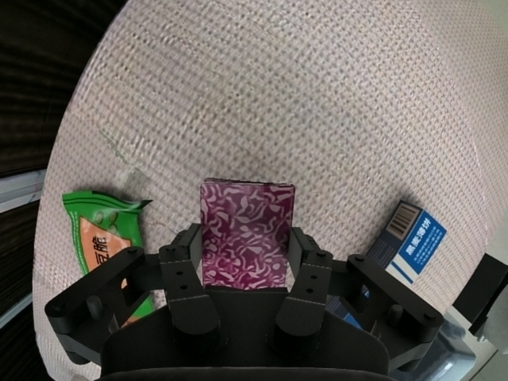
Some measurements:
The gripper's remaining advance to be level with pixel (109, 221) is 7.3cm.
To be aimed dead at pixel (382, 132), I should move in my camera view up.
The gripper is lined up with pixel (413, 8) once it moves 20.8cm to the right and 24.8cm up.
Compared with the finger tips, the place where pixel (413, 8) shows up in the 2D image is higher.
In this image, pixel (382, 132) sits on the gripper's right.
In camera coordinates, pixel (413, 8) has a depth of 18.4cm.
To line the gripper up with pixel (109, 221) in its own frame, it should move 14.7cm to the left and 1.5cm down.
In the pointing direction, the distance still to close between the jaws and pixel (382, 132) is 8.1cm.
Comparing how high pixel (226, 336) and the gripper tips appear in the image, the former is lower.
